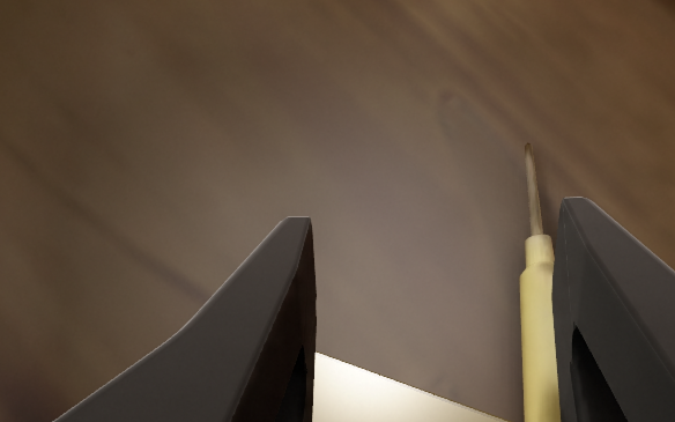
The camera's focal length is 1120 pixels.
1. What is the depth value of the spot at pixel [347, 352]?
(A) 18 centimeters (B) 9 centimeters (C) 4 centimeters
(A) 18 centimeters
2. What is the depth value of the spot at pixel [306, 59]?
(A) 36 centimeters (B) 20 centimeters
(B) 20 centimeters
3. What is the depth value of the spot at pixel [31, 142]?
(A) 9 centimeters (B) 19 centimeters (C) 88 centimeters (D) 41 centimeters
(B) 19 centimeters
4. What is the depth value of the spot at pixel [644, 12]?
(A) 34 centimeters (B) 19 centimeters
(B) 19 centimeters
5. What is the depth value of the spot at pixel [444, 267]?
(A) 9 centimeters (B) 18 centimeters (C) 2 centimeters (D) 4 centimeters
(B) 18 centimeters
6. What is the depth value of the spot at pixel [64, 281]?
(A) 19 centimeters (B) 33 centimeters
(A) 19 centimeters
